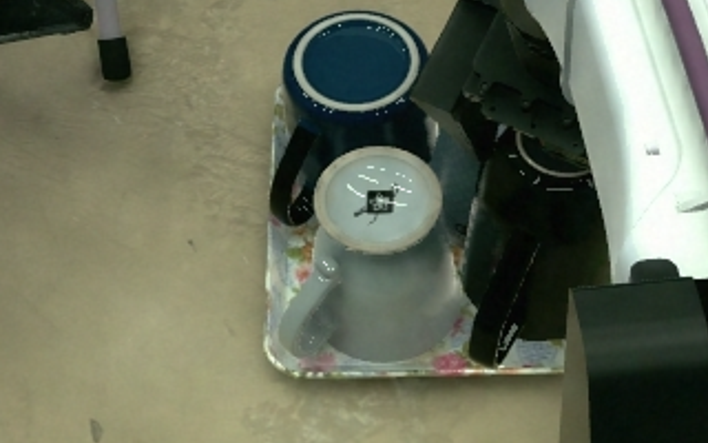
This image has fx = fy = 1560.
How much extra depth does the spot at (527, 85) have over the spot at (589, 390) in mm?
=> 326 mm
What depth does the camera see the spot at (700, 158) at in mm?
=> 388 mm
Tell me the distance between the camera and the spot at (167, 207). Measure in mm.
=> 926 mm
Can you tell me which is farther away, the spot at (58, 337) or the spot at (618, 142)?
=> the spot at (58, 337)
How far away from the viewer does the spot at (567, 441) sit in mm?
=> 389 mm
